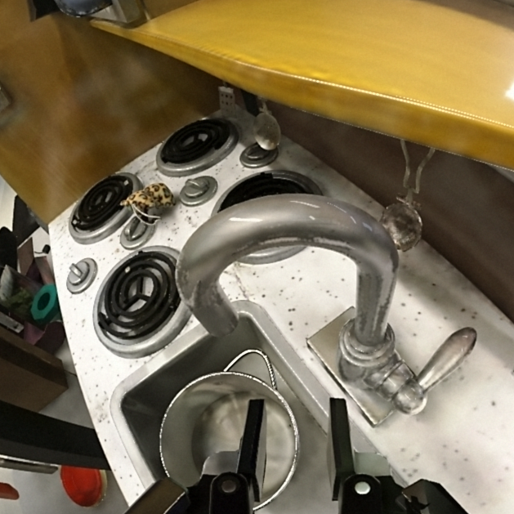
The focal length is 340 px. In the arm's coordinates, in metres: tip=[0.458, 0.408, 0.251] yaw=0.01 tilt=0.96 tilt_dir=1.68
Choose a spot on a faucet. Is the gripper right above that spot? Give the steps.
Faucet: at (207, 242)
Going straight down, the gripper lands at: (328, 441)
Gap right in the image ~ -0.023 m
Gap up in the image ~ 0.051 m
Image right, in the arm's axes = (cos(yaw), sin(yaw)) = (cos(0.01), sin(0.01)) = (1.000, 0.010)
Image up, in the arm's axes = (-sin(yaw), cos(yaw)) = (-0.010, 1.000)
Move = gap right * image right + gap up * image up = -0.023 * (1.000, 0.010) + 0.051 * (-0.010, 1.000) = (-0.024, 0.051) m
New position = tip + move = (0.458, 0.408) + (-0.024, 0.051) = (0.434, 0.459) m
Length of the move = sqrt((-0.024)**2 + 0.051**2) = 0.056 m
Lined up (within 0.02 m)? 0.056 >= 0.02, so no
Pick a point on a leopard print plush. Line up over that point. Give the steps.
Leopard print plush: at (146, 197)
Going straight down, the gripper lands at: (328, 441)
Gap right in the image ~ -0.195 m
Gap up in the image ~ 0.254 m
Image right, in the arm's axes = (cos(yaw), sin(yaw)) = (cos(0.01), sin(0.01)) = (1.000, 0.010)
Image up, in the arm's axes = (-sin(yaw), cos(yaw)) = (-0.010, 1.000)
Move = gap right * image right + gap up * image up = -0.195 * (1.000, 0.010) + 0.254 * (-0.010, 1.000) = (-0.198, 0.252) m
New position = tip + move = (0.458, 0.408) + (-0.198, 0.252) = (0.260, 0.660) m
Length of the move = sqrt((-0.198)**2 + 0.252**2) = 0.320 m
Lined up before moving (within 0.02 m)? 0.320 >= 0.02, so no
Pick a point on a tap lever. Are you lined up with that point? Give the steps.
Tap lever: at (456, 354)
Going straight down, the gripper lands at: (328, 441)
Gap right in the image ~ 0.096 m
Gap up in the image ~ 0.044 m
Image right, in the arm's axes = (cos(yaw), sin(yaw)) = (cos(0.01), sin(0.01)) = (1.000, 0.010)
Image up, in the arm's axes = (-sin(yaw), cos(yaw)) = (-0.010, 1.000)
Move = gap right * image right + gap up * image up = 0.096 * (1.000, 0.010) + 0.044 * (-0.010, 1.000) = (0.096, 0.045) m
New position = tip + move = (0.458, 0.408) + (0.096, 0.045) = (0.554, 0.453) m
Length of the move = sqrt(0.096**2 + 0.045**2) = 0.106 m
Lined up (within 0.02 m)? 0.106 >= 0.02, so no
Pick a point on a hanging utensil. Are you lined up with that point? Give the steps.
Hanging utensil: at (404, 216)
Going straight down, the gripper lands at: (328, 441)
Gap right in the image ~ 0.073 m
Gap up in the image ~ 0.148 m
Image right, in the arm's axes = (cos(yaw), sin(yaw)) = (cos(0.01), sin(0.01)) = (1.000, 0.010)
Image up, in the arm's axes = (-sin(yaw), cos(yaw)) = (-0.010, 1.000)
Move = gap right * image right + gap up * image up = 0.073 * (1.000, 0.010) + 0.148 * (-0.010, 1.000) = (0.072, 0.149) m
New position = tip + move = (0.458, 0.408) + (0.072, 0.149) = (0.530, 0.557) m
Length of the move = sqrt(0.072**2 + 0.149**2) = 0.165 m
Lined up (within 0.02 m)? 0.165 >= 0.02, so no
